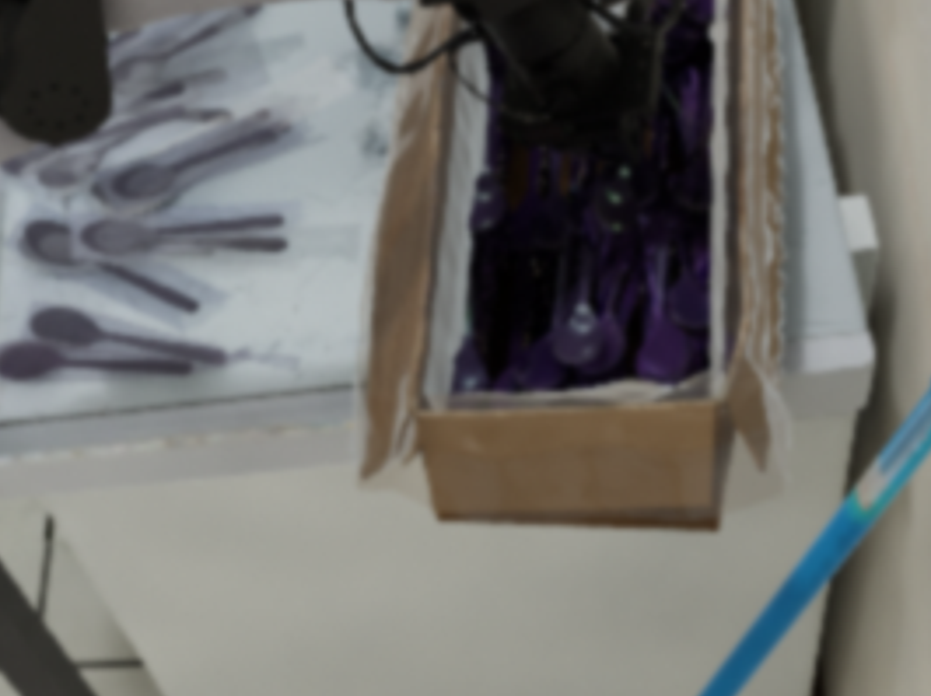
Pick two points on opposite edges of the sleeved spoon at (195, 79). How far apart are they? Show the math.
True span ≈ 11.2 cm
Edge pixels: (126, 103), (262, 58)
Apparent span = √((262 - 126)² + (103 - 58)²) = 143 px
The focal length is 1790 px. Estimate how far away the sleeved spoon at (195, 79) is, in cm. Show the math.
Depth = focal length × true span / apparent span = 1790 × 11.2 / 143 = 140.2 cm
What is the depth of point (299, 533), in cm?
139.6
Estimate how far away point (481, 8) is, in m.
1.02
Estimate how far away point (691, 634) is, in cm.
157.4
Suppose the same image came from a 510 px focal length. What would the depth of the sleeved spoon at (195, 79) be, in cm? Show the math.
Depth = focal length × true span / apparent span = 510 × 11.2 / 143 = 39.9 cm
